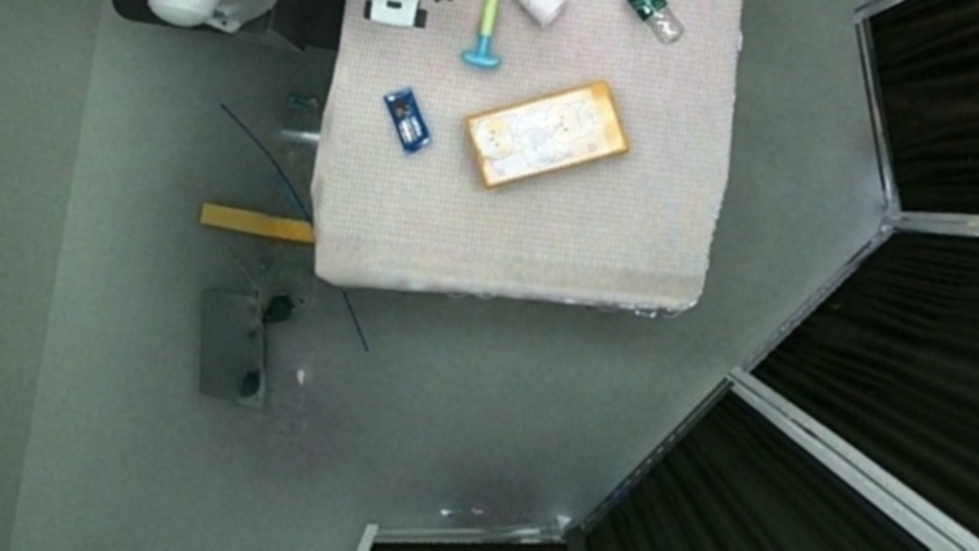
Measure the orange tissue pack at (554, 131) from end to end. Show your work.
Actual size ≈ 27.3 cm
Edges: (474, 154), (618, 114)
Apparent size = √((618 - 474)² + (154 - 114)²) = 149 px
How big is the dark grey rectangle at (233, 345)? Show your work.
Actual size ≈ 25.2 cm
Edges: (232, 401), (235, 291)
Apparent size = √((235 - 232)² + (401 - 291)²) = 110 px
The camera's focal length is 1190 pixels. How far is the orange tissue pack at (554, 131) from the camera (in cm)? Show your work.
Distance from the camera = focal length × actual size / apparent size = 1190 × 27.3 / 149 = 218.0 cm
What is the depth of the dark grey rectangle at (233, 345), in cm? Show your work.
Distance from the camera = focal length × actual size / apparent size = 1190 × 25.2 / 110 = 272.6 cm
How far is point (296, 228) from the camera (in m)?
2.820
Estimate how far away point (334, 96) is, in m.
2.198
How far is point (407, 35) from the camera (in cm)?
222.4
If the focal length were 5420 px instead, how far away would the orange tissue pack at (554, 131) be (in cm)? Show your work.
Distance from the camera = focal length × actual size / apparent size = 5420 × 27.3 / 149 = 993.1 cm
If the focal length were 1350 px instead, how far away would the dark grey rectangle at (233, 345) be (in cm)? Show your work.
Distance from the camera = focal length × actual size / apparent size = 1350 × 25.2 / 110 = 309.3 cm
